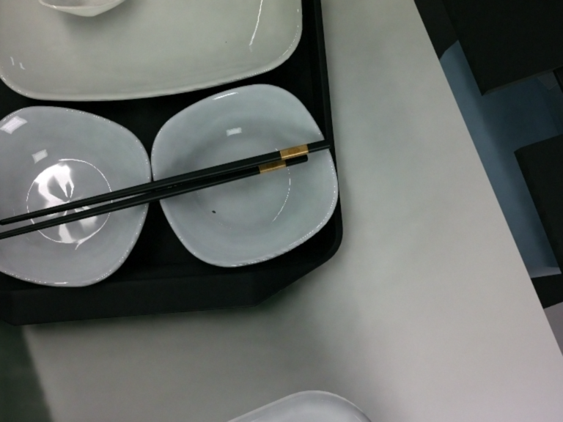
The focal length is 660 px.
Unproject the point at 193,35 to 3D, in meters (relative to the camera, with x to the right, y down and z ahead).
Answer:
(-0.068, -0.136, 0.514)

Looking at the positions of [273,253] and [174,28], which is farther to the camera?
[174,28]

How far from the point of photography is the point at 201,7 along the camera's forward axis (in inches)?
20.40

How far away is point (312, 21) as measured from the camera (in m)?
0.518

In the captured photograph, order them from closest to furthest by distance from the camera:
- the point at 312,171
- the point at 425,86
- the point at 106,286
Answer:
the point at 106,286, the point at 312,171, the point at 425,86

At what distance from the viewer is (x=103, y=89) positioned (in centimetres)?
49.4

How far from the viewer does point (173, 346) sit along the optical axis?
488 millimetres

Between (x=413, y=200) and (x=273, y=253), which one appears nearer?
(x=273, y=253)

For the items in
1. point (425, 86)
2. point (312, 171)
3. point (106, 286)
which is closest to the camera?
point (106, 286)

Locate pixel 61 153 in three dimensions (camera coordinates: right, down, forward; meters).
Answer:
(-0.165, -0.043, 0.498)

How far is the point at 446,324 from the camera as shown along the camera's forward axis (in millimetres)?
497

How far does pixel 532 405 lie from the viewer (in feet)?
1.607

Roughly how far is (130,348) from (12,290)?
93 millimetres

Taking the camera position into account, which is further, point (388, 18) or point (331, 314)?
point (388, 18)

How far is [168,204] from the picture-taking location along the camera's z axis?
47.2 cm

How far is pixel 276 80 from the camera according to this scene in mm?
519

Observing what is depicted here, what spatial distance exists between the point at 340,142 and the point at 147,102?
15.3cm

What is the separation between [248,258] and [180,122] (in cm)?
11.1

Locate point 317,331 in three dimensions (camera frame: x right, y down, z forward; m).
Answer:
(0.026, 0.090, 0.493)

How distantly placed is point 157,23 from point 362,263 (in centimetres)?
24.3

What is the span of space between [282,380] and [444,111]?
24.3 centimetres

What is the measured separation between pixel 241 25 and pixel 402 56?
0.130 meters

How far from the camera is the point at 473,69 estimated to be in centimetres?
53.0
